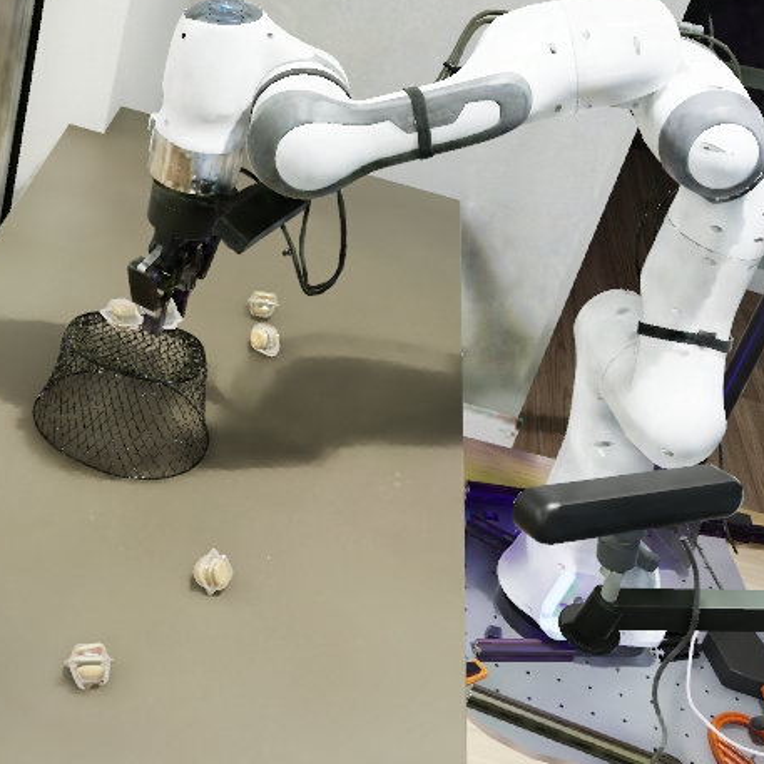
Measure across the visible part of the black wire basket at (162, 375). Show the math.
True span ≈ 18.0 cm
Edge pixels: (47, 381), (203, 414)
Span in the image = √((203 - 47)² + (414 - 381)²) = 159 px
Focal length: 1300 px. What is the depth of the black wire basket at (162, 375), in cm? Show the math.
Depth = focal length · true span / span in the image = 1300 · 18.0 / 159 = 147.2 cm
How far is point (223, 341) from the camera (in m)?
1.654
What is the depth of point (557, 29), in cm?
121.4
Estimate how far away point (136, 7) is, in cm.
201.8
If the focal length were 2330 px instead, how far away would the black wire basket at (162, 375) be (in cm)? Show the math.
Depth = focal length · true span / span in the image = 2330 · 18.0 / 159 = 263.8 cm
